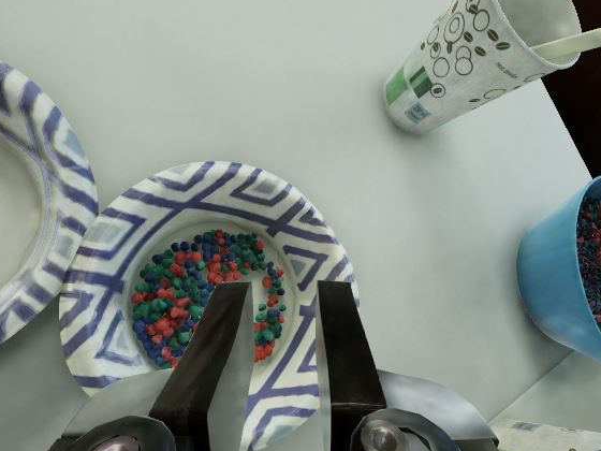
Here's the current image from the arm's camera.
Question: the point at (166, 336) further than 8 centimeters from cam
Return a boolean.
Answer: True

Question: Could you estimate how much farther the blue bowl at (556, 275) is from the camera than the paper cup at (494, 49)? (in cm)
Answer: 6.3 centimeters

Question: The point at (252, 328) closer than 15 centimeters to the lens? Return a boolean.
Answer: True

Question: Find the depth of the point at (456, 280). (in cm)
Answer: 29.6 centimeters

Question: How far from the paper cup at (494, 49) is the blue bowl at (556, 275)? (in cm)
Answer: 18.0 centimeters

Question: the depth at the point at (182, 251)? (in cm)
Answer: 20.7 centimeters

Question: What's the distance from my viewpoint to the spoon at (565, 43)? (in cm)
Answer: 22.7 centimeters

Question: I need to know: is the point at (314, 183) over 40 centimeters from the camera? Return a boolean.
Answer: False

